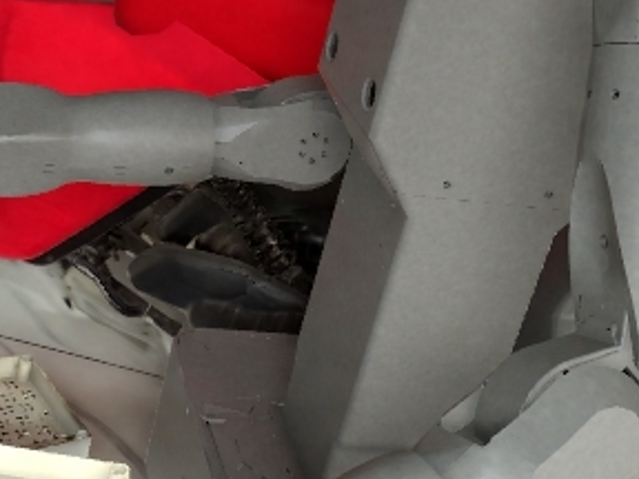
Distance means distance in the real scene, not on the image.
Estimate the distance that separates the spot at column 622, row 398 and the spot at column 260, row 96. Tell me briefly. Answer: Best guess: 0.64 m.
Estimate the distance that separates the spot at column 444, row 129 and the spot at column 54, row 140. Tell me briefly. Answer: Best guess: 0.40 m.
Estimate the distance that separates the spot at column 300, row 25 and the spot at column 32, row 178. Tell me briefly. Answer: Best guess: 0.42 m.
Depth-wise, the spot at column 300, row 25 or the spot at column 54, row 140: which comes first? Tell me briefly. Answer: The spot at column 54, row 140 is nearer the lens.
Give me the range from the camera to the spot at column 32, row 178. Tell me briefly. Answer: Looks like 1.33 m.
